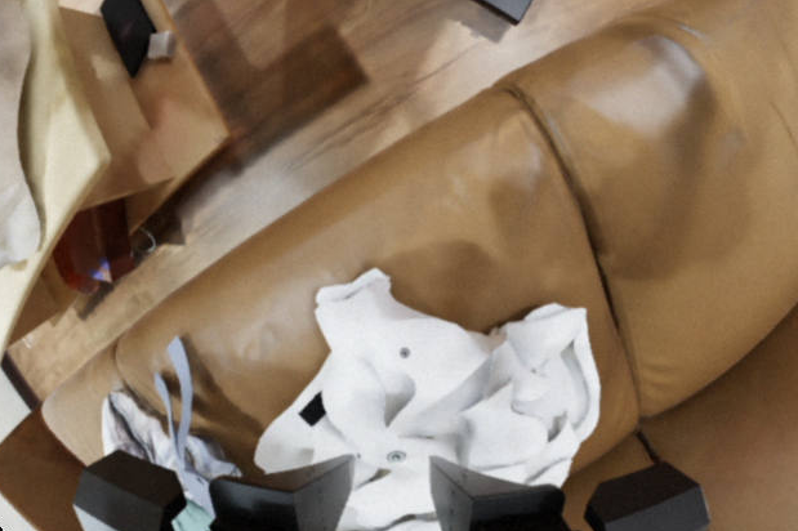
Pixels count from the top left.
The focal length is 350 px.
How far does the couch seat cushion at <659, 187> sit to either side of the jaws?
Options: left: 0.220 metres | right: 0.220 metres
right: 0.220 metres

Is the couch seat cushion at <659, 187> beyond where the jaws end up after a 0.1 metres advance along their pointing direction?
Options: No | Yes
No

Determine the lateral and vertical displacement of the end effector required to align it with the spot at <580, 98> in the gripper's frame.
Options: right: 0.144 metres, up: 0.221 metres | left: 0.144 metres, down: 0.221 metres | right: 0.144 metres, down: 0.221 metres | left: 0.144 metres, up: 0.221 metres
right: 0.144 metres, up: 0.221 metres

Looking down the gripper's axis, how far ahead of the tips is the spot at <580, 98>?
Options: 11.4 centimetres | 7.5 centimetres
7.5 centimetres

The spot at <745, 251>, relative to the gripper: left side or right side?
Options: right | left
right

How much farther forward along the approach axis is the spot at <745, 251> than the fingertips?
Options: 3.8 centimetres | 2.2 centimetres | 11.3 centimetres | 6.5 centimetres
11.3 centimetres

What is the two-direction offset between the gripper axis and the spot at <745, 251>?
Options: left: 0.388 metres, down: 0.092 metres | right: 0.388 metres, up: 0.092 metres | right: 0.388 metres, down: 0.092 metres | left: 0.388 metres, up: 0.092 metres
right: 0.388 metres, up: 0.092 metres

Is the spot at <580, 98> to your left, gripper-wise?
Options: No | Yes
No

